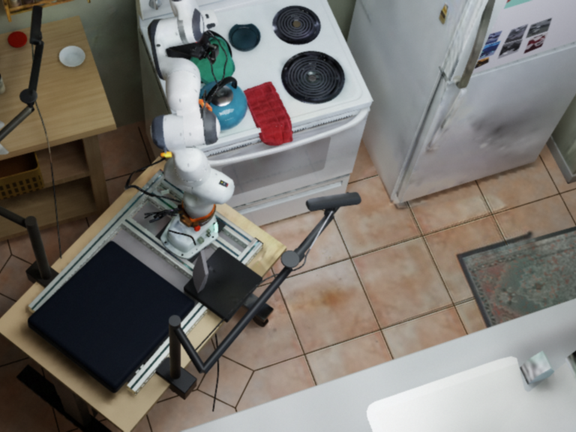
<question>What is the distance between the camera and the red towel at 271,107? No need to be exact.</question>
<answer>13 ft</answer>
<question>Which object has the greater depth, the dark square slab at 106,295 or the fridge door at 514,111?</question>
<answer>the fridge door</answer>
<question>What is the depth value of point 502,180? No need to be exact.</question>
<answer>16 ft</answer>
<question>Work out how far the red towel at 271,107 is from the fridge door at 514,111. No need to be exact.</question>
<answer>3 ft</answer>
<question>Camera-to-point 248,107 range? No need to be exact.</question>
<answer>13 ft</answer>
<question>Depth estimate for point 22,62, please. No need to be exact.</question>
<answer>13 ft</answer>
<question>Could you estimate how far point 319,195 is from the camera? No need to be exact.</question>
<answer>15 ft</answer>
